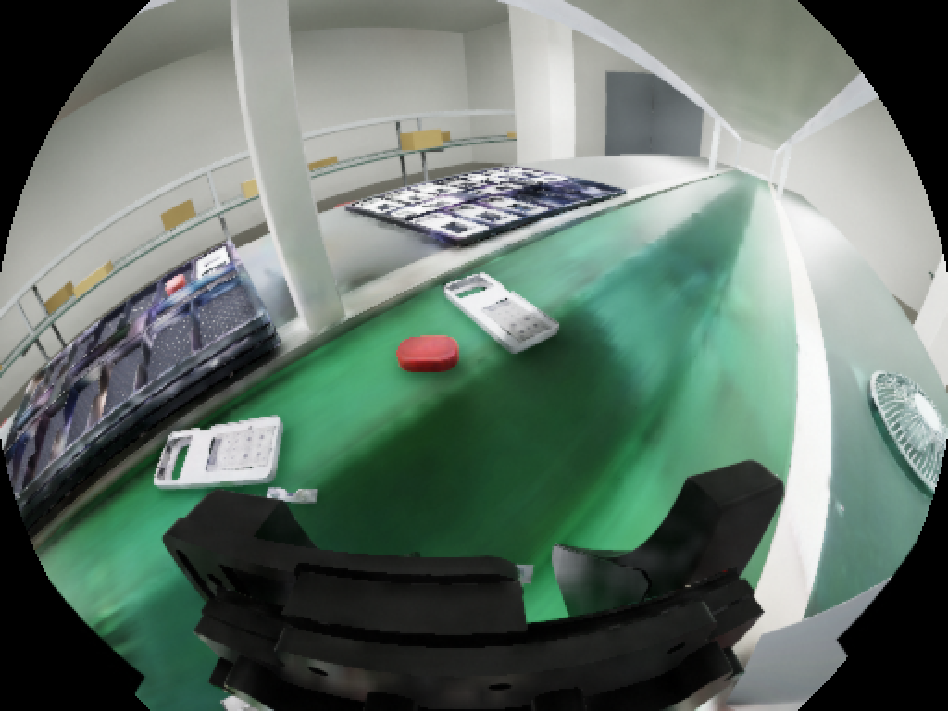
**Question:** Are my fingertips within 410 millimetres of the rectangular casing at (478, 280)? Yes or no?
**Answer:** yes

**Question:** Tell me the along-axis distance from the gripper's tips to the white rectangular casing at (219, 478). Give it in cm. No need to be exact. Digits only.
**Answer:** 5

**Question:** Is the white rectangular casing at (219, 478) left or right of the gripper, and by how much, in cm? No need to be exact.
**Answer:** left by 20

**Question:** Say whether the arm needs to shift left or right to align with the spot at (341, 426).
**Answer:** left

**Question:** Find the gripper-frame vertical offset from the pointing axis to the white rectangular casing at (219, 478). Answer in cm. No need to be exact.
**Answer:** down by 1

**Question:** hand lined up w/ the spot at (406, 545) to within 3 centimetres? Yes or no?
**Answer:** no

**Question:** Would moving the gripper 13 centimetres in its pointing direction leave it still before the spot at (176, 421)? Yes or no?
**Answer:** no

